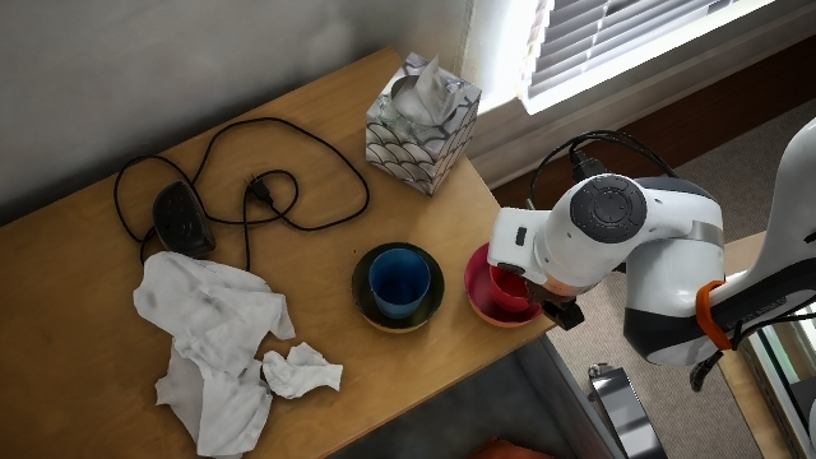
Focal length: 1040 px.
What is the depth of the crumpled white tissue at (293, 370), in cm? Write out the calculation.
Physical size: about 8.7 cm
Endpoints: (265, 375), (333, 364)
Apparent size = sqrt((333 - 265)^2 + (375 - 364)^2) = 69 px
Depth = focal length * physical size / apparent size = 1040 * 8.7 / 69 = 131.1 cm
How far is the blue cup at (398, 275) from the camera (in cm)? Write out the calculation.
Physical size: about 8.6 cm
Endpoints: (390, 250), (411, 313)
Apparent size = sqrt((411 - 390)^2 + (313 - 250)^2) = 66 px
Depth = focal length * physical size / apparent size = 1040 * 8.6 / 66 = 135.5 cm
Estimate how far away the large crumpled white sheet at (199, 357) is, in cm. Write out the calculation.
Physical size: about 20.5 cm
Endpoints: (179, 417), (230, 266)
Apparent size = sqrt((230 - 179)^2 + (417 - 266)^2) = 159 px
Depth = focal length * physical size / apparent size = 1040 * 20.5 / 159 = 134.1 cm
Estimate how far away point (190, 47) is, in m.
1.32
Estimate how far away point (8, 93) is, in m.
1.23
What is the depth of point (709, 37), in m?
2.20
